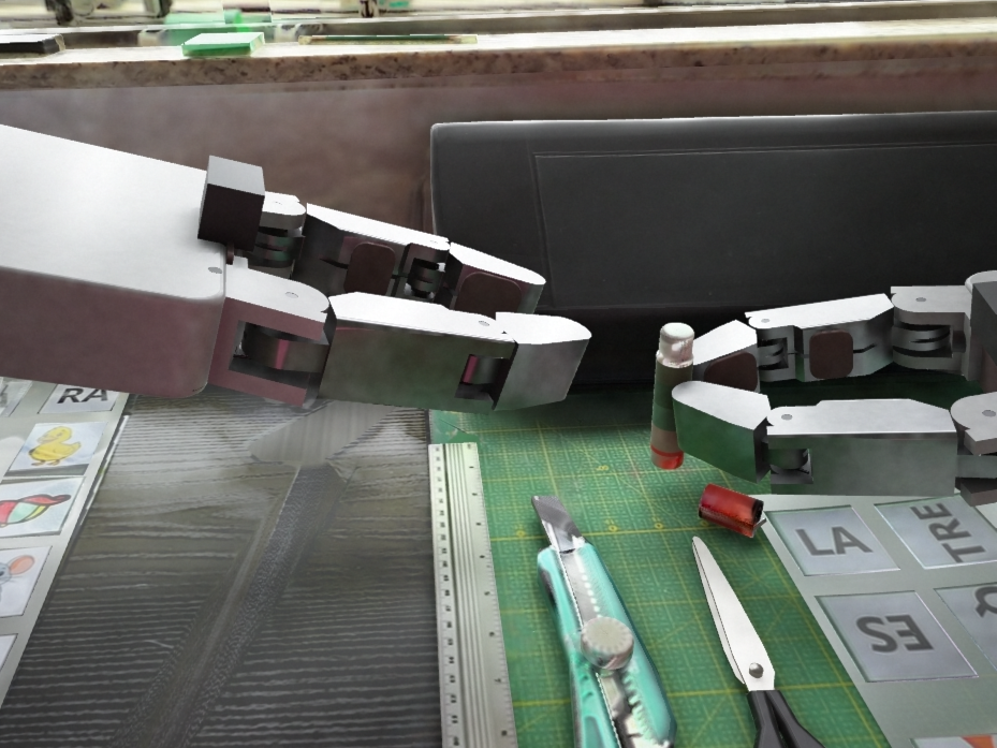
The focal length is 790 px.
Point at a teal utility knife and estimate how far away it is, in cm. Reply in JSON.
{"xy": [602, 716], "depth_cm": 31.9}
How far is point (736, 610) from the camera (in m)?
0.373
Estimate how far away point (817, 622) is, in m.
0.373
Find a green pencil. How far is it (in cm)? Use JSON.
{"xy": [355, 39], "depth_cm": 61.6}
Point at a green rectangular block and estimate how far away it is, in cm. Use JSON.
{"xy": [205, 41], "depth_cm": 59.6}
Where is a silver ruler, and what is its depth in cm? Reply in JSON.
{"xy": [458, 617], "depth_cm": 37.8}
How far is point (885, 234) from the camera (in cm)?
52.8
